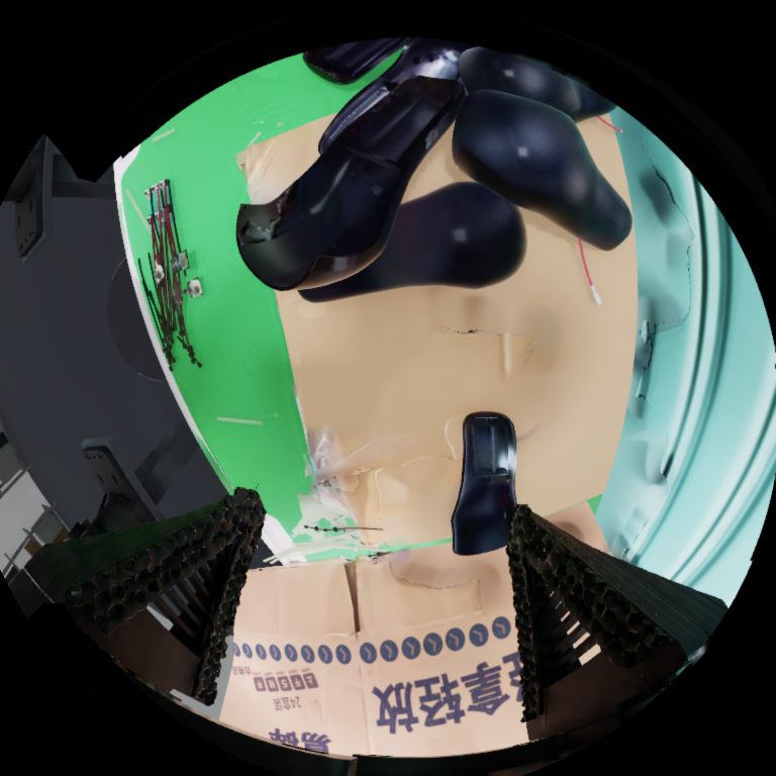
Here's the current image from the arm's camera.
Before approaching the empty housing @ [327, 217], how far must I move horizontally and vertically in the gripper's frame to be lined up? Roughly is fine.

Left: 4 centimetres / up: 11 centimetres.

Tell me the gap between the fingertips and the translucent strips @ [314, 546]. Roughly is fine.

25 centimetres.

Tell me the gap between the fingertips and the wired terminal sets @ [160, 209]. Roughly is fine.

24 centimetres.

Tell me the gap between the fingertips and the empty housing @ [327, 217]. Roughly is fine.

15 centimetres.

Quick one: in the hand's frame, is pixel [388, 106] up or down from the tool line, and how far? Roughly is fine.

Up: 18 centimetres.

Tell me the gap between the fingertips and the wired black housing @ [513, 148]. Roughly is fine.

16 centimetres.

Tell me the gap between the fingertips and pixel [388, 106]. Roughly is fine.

20 centimetres.

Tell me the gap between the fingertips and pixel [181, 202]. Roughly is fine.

24 centimetres.

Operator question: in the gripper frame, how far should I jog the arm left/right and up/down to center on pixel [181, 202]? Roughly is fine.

Left: 16 centimetres / up: 15 centimetres.

